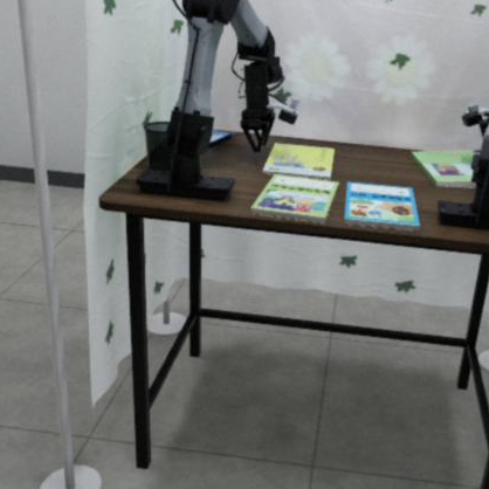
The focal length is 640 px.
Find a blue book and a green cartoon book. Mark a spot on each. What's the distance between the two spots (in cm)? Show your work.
Blue book: pixel (358, 208), depth ≈ 133.5 cm
Green cartoon book: pixel (287, 190), depth ≈ 140.0 cm
Difference in the image plane ≈ 15.8 cm
Depth difference = 140.0 − 133.5 = 6.5 cm
Straight-line distance = √(difference in the image plane² + depth difference²) = √(15.8² + 6.5²) = 17.1 cm
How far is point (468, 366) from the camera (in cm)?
197.8
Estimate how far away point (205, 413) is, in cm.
181.9
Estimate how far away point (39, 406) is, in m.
1.793
